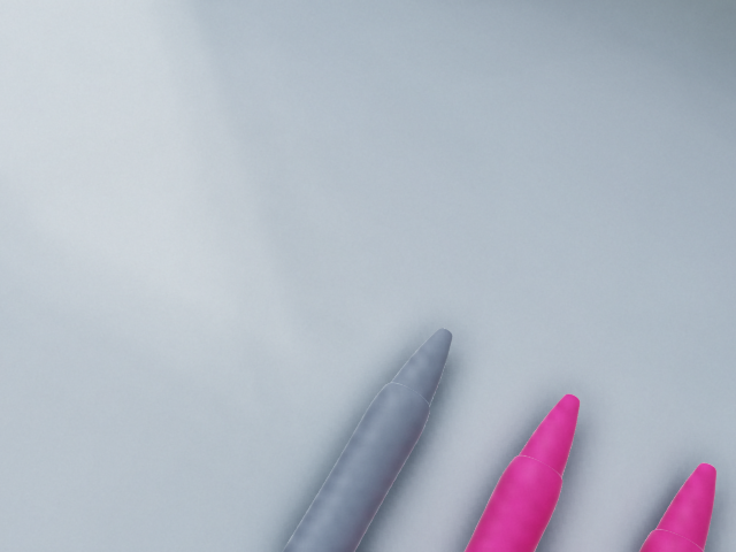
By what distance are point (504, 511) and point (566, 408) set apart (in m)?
0.025

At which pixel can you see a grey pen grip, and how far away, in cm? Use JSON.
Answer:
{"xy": [329, 531], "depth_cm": 15.5}

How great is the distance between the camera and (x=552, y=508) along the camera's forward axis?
16.1cm

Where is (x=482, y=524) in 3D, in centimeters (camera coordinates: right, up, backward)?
(2.1, -4.7, -15.9)

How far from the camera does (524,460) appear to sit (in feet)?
0.536

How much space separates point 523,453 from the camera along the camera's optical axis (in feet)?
0.544

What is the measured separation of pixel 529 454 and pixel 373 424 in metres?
0.031

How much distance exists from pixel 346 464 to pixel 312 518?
1.2cm

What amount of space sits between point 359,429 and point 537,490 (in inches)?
1.40

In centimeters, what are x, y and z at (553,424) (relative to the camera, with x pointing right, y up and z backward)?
(3.6, -2.9, -16.7)

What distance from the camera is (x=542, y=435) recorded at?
0.546 ft

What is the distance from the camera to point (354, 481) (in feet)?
0.523

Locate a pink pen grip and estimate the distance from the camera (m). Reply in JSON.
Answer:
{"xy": [536, 499], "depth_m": 0.159}

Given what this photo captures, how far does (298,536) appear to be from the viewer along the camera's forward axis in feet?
0.512

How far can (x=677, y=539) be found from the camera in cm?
15.6

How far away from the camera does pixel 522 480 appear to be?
160 millimetres
